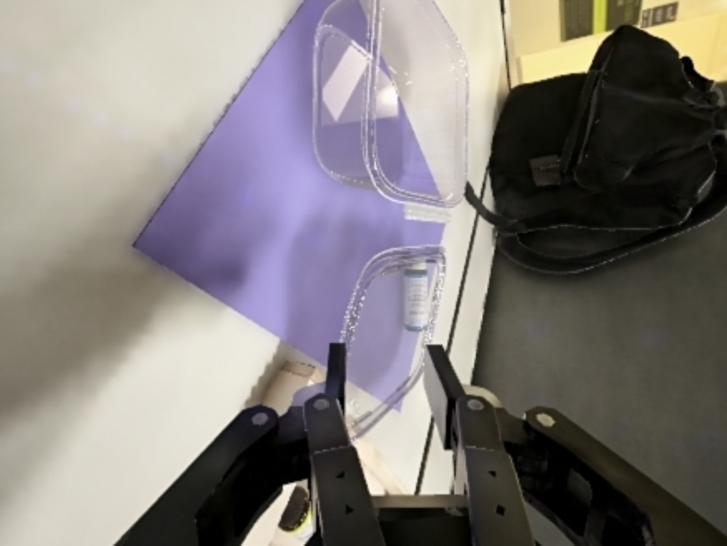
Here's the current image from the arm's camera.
- How far is the clear container at (423, 130) from where the picture was taken? Answer in centimeters. No need to be exact.
- 35 cm
- Length of the straight line joining the clear container at (423, 130) and the spot at pixel (606, 471)? Answer in centimeters. No need to be exact.
- 31 cm
- How far off is the spot at pixel (594, 190) from whoever took this picture? Answer in centimeters. No need to be exact.
- 62 cm
